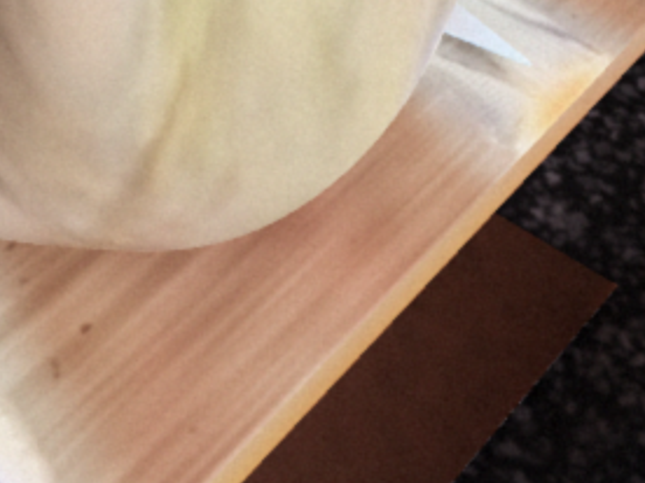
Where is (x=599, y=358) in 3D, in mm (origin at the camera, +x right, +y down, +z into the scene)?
(187, 79, 1038)

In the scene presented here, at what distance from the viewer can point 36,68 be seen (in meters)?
0.36

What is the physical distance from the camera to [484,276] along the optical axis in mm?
1049

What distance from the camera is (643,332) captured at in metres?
1.06

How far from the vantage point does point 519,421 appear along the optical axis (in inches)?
38.88

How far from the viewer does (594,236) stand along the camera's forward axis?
1110 mm

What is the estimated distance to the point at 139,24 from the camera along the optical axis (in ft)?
1.22

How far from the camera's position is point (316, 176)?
468 millimetres

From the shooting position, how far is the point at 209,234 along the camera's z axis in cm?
44.5

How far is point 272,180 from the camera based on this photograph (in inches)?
17.79

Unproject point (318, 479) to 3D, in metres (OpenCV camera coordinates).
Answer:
(-0.003, 0.143, 0.912)

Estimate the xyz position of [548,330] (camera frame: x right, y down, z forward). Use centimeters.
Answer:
(15.2, 6.0, 103.2)
